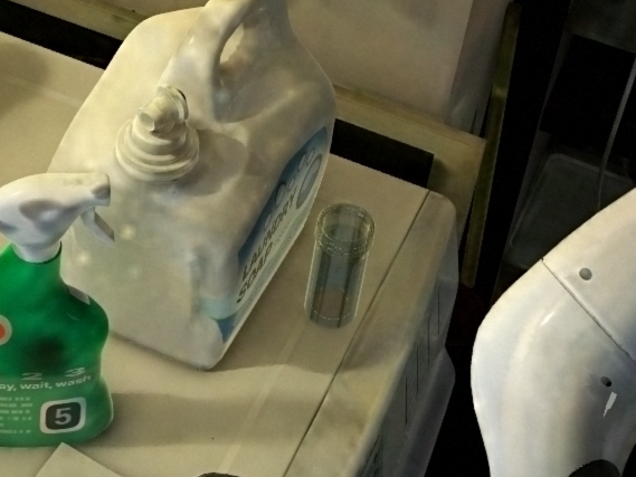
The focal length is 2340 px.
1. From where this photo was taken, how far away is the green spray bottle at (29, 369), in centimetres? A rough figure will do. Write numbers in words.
One hundred sixty-nine centimetres.
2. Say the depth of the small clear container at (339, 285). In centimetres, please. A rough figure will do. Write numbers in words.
One hundred eighty-two centimetres.
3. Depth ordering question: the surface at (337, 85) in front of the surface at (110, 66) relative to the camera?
No.
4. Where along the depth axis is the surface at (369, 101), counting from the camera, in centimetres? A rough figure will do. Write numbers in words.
Two hundred nine centimetres.
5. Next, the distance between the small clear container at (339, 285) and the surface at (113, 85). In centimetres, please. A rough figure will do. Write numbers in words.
Twenty-four centimetres.
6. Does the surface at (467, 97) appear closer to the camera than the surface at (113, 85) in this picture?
No.
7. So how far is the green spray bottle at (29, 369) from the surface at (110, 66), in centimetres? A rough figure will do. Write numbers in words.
Twenty-five centimetres.
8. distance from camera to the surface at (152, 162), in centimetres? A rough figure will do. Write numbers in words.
One hundred sixty-eight centimetres.
